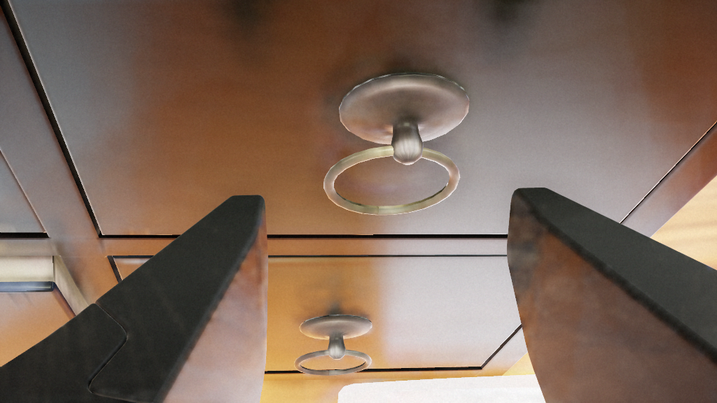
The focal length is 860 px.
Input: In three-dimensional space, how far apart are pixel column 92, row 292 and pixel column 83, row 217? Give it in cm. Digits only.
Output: 3.7
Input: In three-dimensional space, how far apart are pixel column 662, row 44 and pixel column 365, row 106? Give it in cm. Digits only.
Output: 3.6
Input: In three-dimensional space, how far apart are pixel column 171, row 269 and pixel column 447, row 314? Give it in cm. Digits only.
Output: 12.2
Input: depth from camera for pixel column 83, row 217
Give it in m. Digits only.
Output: 0.137
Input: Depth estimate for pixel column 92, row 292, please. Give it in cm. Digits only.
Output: 17.0
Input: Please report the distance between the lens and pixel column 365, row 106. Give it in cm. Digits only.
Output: 10.8
